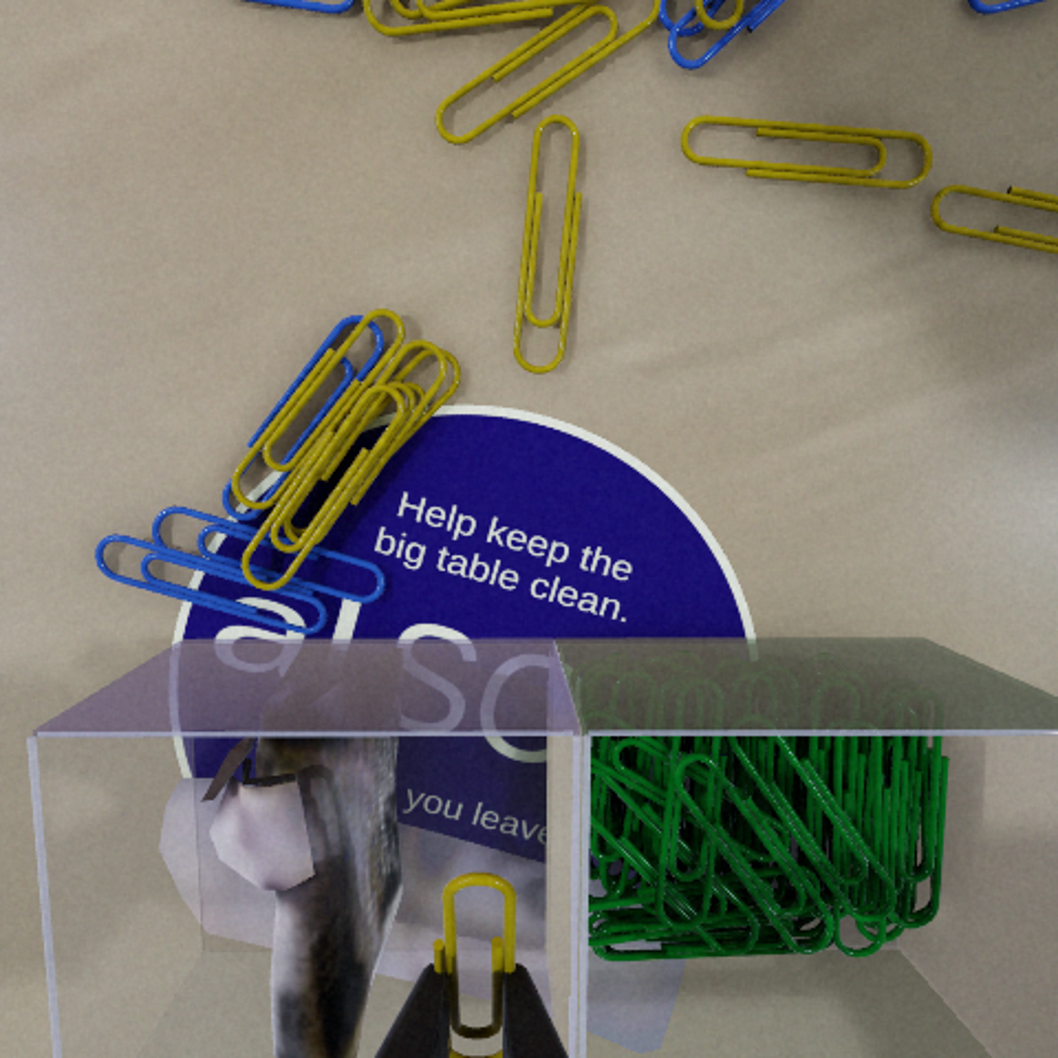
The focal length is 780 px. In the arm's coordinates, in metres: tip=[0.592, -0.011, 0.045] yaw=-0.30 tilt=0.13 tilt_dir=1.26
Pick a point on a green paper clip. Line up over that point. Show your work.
Green paper clip: at (671, 796)
Going straight down, the gripper lands at: (480, 800)
Offset right in the picture: about 0.036 m
Offset up in the picture: about 0.011 m
Picture right, in the arm's axes = (cos(yaw), sin(yaw)) = (cos(-0.30), sin(-0.30)) = (0.955, -0.296)
Picture up, in the arm's axes = (-sin(yaw), cos(yaw)) = (0.296, 0.955)
Move = offset right * picture right + offset up * picture up = 0.036 * (0.955, -0.296) + 0.011 * (0.296, 0.955) = (0.038, 0.000) m
Target = tip + move = (0.592, -0.011) + (0.038, 0.000) = (0.630, -0.011) m
Length of the move = sqrt(0.038^2 + 0.000^2) = 0.038 m
Lined up before moving (within 0.02 m)? 0.038 >= 0.02, so no
